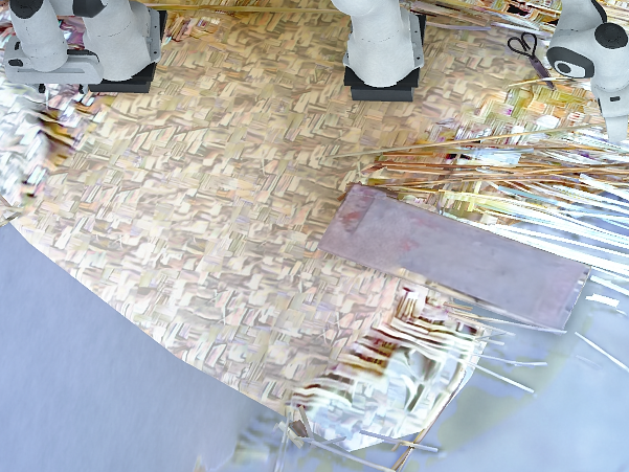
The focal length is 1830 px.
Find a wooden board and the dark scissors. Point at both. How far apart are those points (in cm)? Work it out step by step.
Wooden board: pixel (537, 276), depth ≈ 386.5 cm
Dark scissors: pixel (533, 61), depth ≈ 422.4 cm
Difference across the image ≈ 48.7 cm
Depth difference = 422.4 - 386.5 = 35.9 cm
Straight-line distance = √(difference across the image² + depth difference²) = √(48.7² + 35.9²) = 60.5 cm
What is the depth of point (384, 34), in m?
4.029
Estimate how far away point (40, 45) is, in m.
3.674
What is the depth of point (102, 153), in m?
4.188
